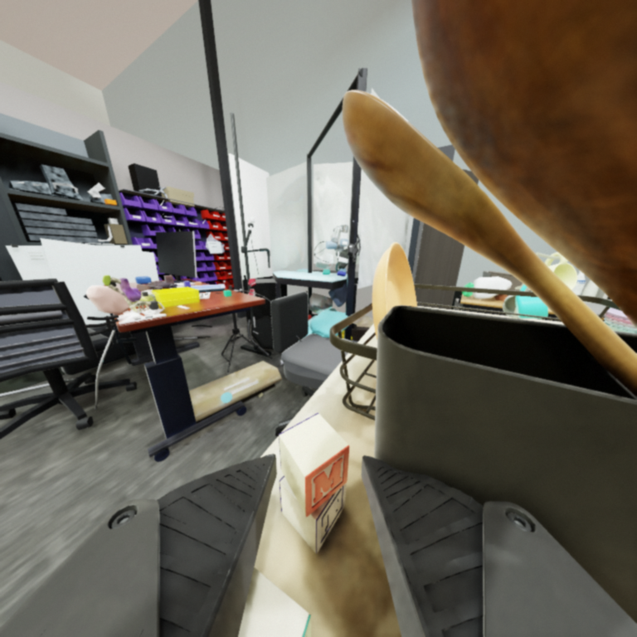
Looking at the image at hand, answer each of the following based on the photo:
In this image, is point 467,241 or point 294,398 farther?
point 294,398

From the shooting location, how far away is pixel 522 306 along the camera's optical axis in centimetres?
43.0

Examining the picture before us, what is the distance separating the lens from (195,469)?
0.978 meters

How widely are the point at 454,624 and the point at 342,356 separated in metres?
0.166

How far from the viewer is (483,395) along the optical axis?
0.209ft

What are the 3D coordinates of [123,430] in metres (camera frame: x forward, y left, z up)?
(1.191, 1.169, -0.673)

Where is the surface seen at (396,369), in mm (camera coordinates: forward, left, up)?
(79, -31, -20)

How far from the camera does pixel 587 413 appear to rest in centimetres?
5.2

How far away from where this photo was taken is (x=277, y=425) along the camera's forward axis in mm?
1232

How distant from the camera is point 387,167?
82 millimetres

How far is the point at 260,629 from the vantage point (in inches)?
2.85

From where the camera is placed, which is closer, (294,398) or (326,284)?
(294,398)

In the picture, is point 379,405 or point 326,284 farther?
point 326,284

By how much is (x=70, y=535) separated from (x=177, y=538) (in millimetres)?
1353

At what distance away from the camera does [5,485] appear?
90.7cm

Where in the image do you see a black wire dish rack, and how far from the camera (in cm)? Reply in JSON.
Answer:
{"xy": [357, 351], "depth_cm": 14.7}

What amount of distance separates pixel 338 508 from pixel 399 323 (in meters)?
0.123

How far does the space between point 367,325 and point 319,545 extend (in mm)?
1609
